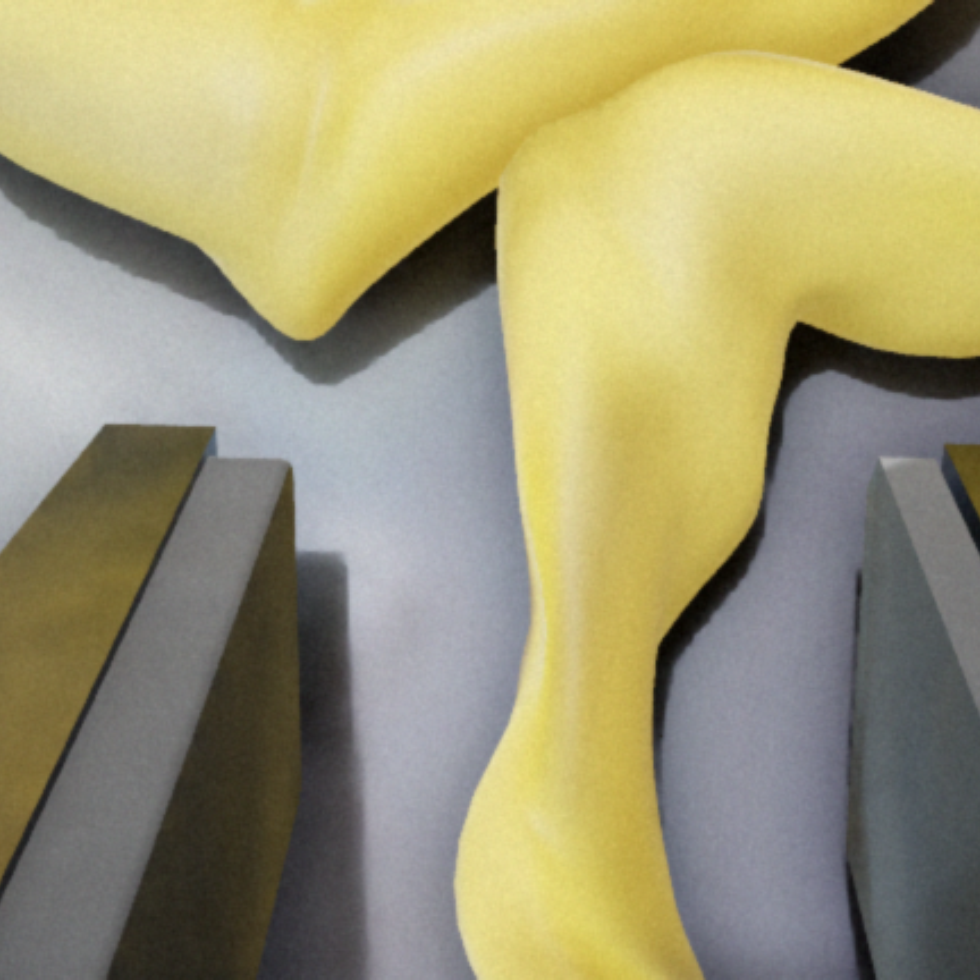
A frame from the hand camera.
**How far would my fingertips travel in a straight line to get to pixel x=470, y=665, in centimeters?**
0.8

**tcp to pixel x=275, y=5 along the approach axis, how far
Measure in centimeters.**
0.9

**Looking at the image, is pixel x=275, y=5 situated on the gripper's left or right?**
left

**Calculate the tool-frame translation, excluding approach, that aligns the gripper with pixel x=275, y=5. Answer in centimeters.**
left by 1.1, up by 2.2

